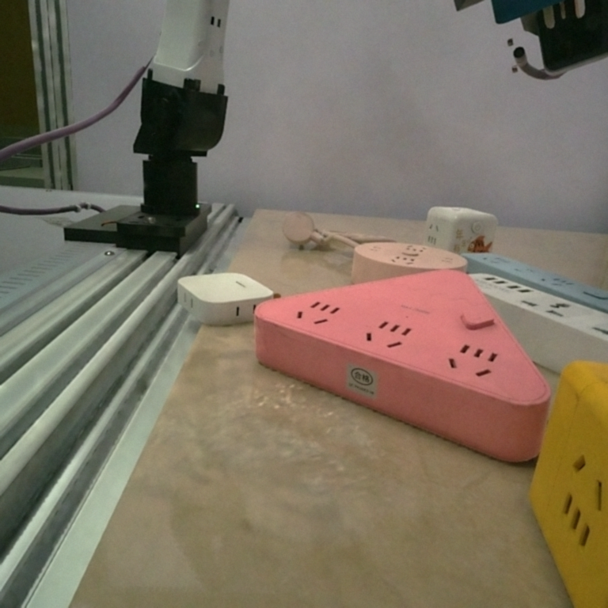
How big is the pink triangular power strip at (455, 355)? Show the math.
Real size ≈ 13.7 cm
Opposite edges: (302, 294), (551, 394)
Size in pixels = √((551 - 302)² + (394 - 294)²) = 268 px
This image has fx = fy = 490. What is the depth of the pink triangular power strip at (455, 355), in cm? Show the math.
Distance from the camera = focal length · real size / size in pixels = 490 · 13.7 / 268 = 25.0 cm
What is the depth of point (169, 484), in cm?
17.7
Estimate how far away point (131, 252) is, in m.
0.501
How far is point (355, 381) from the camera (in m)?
0.236
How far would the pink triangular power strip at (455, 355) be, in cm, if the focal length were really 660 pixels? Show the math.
Distance from the camera = focal length · real size / size in pixels = 660 · 13.7 / 268 = 33.7 cm
